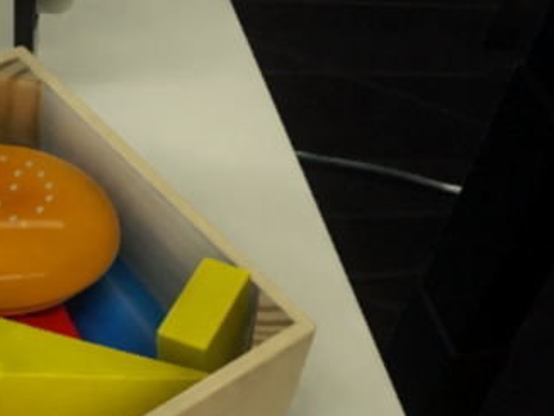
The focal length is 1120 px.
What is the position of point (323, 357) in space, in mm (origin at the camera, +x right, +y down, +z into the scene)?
(15, 48, 354)

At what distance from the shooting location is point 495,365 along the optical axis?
33.31 inches

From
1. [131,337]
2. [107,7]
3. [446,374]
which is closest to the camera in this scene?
[131,337]

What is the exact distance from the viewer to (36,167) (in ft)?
1.026

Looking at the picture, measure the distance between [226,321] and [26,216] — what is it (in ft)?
0.204

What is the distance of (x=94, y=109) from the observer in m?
0.419

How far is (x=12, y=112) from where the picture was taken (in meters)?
0.336

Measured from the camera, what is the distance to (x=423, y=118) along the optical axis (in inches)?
67.40

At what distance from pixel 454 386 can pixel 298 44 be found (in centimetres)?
102.0

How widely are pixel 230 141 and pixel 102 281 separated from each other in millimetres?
119

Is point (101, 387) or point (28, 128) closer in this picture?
point (101, 387)

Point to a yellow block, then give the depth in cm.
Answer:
(204, 301), 27.7 cm

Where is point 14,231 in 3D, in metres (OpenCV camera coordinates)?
(-0.068, 0.006, 0.290)

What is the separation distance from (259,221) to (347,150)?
1.237 m

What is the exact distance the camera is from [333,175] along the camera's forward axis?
1.576m

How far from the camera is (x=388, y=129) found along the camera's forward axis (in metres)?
1.674

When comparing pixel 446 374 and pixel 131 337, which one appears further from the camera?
pixel 446 374

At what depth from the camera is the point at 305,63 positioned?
1753mm
